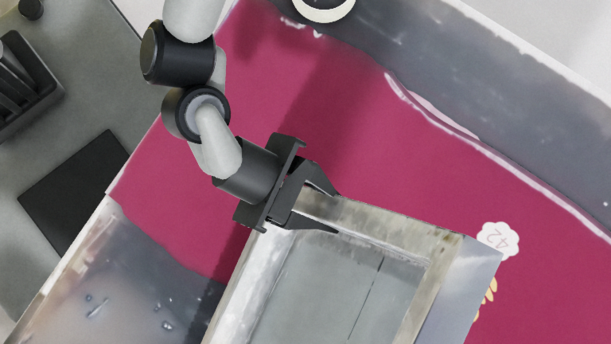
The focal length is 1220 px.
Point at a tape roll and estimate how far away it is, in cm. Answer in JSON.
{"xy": [332, 17], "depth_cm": 152.2}
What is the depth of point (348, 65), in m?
1.537
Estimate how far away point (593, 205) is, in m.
1.516
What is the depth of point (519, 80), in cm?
153.6
